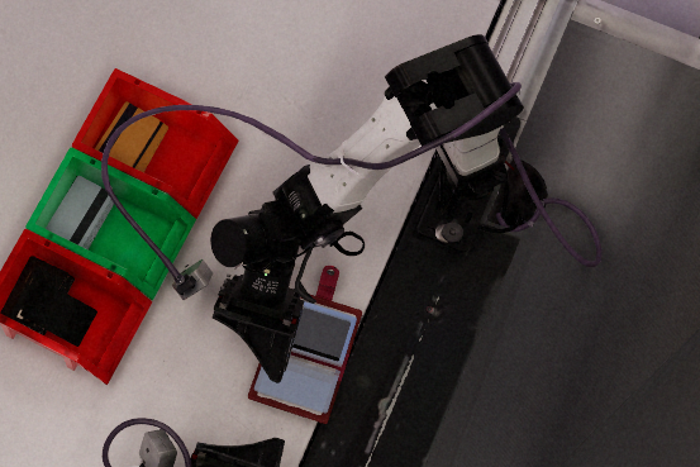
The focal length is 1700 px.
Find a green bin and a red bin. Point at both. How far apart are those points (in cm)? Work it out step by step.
Green bin: at (113, 239), depth ≈ 221.0 cm
Red bin: at (95, 282), depth ≈ 217.2 cm
Gap across the image ≈ 5.9 cm
Depth gap = 221.0 - 217.2 = 3.8 cm
Straight-line distance = √(gap across the image² + depth gap²) = √(5.9² + 3.8²) = 7.0 cm
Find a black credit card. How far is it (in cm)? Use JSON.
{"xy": [18, 300], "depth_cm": 218.0}
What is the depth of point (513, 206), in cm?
222.1
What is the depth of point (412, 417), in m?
2.134
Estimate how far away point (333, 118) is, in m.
2.252
